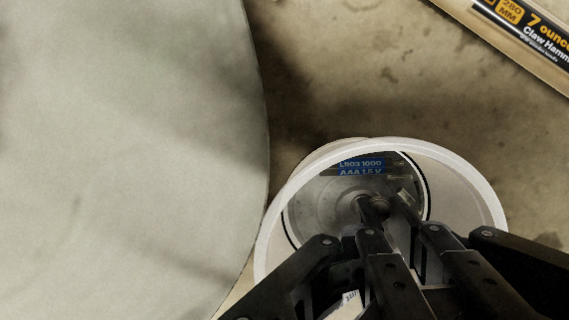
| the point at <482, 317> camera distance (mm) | 74 |
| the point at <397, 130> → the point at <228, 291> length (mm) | 129 |
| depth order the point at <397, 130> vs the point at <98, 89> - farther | point at <397, 130> |
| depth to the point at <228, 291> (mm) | 128 |
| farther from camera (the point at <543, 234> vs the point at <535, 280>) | point at <543, 234> |
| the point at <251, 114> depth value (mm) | 112 |
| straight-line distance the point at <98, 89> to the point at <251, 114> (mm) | 61 |
